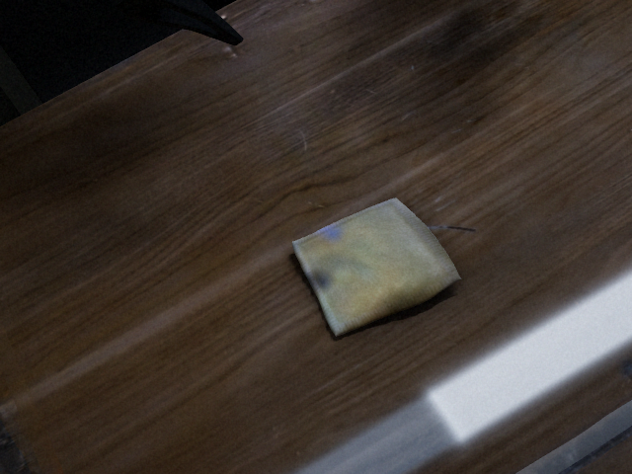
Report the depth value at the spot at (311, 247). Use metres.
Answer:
1.29 meters.
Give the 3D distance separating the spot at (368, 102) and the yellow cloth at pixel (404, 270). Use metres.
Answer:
0.16 meters.
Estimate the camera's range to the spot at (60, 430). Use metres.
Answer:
1.25 meters.
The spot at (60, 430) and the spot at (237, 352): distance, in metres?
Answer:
0.14 meters.
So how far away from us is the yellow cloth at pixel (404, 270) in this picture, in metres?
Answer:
1.28 meters.
